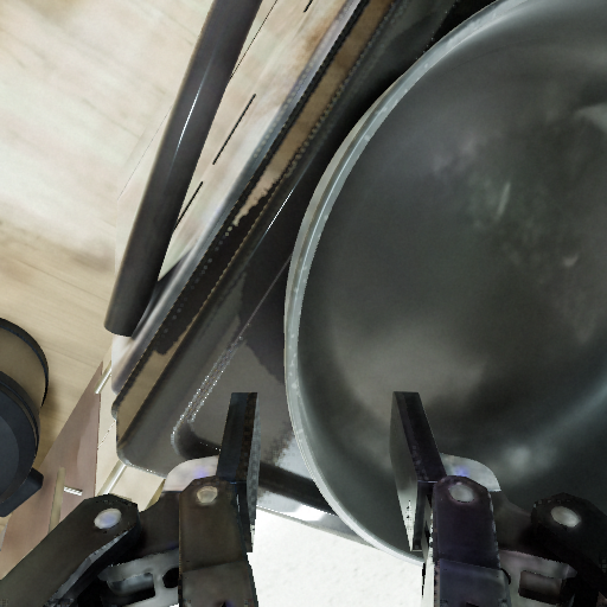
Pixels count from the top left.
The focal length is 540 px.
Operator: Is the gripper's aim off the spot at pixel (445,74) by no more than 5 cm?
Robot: no
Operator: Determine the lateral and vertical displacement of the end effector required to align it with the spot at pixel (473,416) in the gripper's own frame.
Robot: right 9 cm and down 9 cm
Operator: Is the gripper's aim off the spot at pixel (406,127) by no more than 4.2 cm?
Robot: no
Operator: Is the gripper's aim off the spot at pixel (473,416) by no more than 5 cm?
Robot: no
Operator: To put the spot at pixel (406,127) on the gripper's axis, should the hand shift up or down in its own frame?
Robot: up
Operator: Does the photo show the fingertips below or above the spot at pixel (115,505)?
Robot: above
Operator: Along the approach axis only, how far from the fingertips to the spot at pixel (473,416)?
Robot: 13 cm
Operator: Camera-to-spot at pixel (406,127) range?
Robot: 24 cm
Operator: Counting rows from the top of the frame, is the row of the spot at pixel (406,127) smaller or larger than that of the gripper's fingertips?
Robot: smaller
